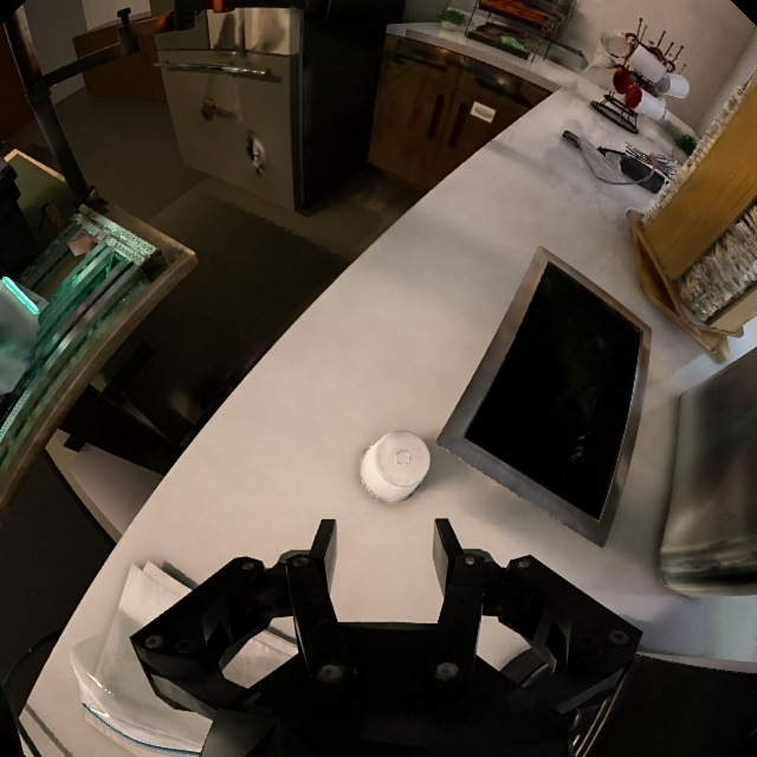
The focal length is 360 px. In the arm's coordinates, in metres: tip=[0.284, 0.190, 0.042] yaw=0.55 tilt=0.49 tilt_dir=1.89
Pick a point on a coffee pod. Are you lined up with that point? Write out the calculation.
Coffee pod: pixel (398, 474)
Spot straight below the gripper: (367, 533)
Offset right in the image ≈ 0.014 m
Offset up in the image ≈ 0.036 m
Image right, in the arm's axes = (cos(yaw), sin(yaw)) = (cos(0.55), sin(0.55)) = (0.853, 0.523)
Image up, in the arm's axes = (-sin(yaw), cos(yaw)) = (-0.523, 0.853)
Move = offset right × image right + offset up × image up = 0.014 × (0.853, 0.523) + 0.036 × (-0.523, 0.853) = (-0.007, 0.038) m
Goal = tip + move = (0.284, 0.190) + (-0.007, 0.038) = (0.277, 0.228) m
Length of the move = √((-0.007)² + 0.038²) = 0.039 m
Lined up (within 0.02 m)? 0.039 ≥ 0.02, so no
